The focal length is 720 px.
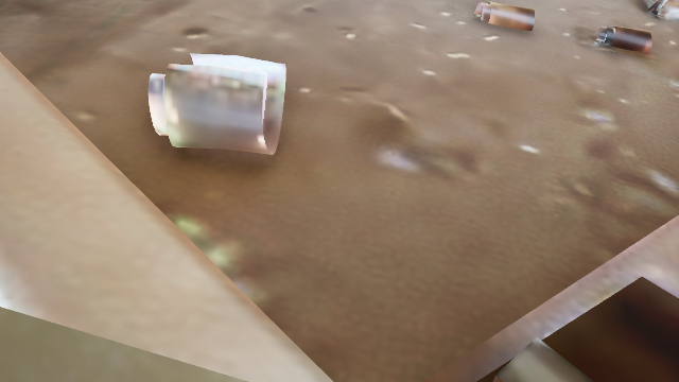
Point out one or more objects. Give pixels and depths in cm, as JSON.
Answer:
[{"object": "curled shaving", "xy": [500, 14], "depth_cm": 31.6}]

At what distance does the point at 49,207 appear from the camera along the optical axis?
92mm

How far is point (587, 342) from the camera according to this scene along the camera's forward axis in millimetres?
113

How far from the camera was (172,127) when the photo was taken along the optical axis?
0.614 ft

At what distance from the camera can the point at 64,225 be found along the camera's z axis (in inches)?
3.53

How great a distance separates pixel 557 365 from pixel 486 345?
0.036ft

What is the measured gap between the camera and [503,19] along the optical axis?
0.317m

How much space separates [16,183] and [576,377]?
0.081 metres

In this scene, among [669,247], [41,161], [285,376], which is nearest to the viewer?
[285,376]

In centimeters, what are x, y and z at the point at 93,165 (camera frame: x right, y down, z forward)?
(-3.4, -0.4, 10.1)

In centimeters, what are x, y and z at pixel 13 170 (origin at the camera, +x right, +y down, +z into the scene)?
(-4.4, -0.3, 9.7)

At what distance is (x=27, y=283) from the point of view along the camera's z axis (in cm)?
8.1

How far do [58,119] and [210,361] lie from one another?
0.054m

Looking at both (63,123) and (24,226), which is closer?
(24,226)

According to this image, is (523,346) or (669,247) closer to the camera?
(523,346)

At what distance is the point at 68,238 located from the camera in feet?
0.288

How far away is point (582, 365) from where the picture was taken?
0.356ft
